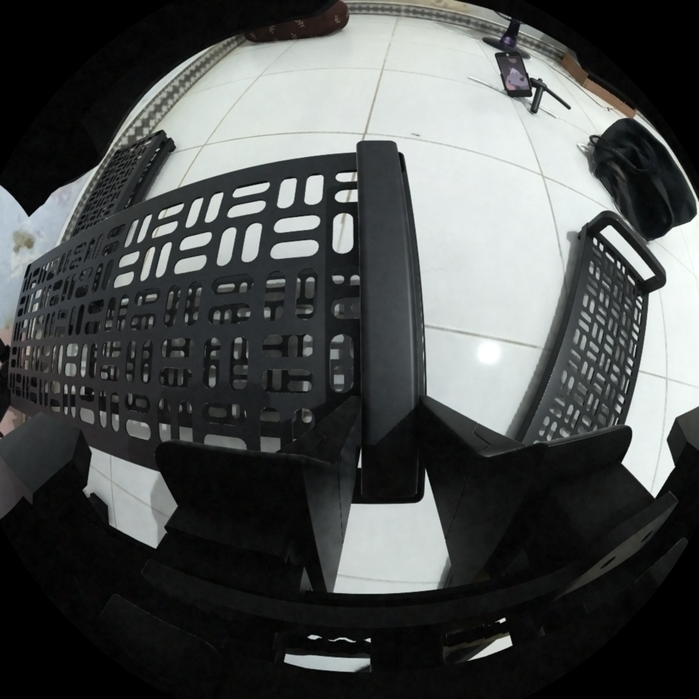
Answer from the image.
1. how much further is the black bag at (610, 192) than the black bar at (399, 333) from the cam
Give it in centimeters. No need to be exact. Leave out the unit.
28
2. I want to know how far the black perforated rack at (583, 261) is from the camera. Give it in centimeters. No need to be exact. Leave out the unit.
33
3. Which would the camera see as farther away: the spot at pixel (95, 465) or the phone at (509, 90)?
phone at (509, 90)
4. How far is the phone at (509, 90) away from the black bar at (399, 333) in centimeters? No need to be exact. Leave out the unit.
97
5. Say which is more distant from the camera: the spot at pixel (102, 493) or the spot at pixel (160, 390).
spot at pixel (102, 493)
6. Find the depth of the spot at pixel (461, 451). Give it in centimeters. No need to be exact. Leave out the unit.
6
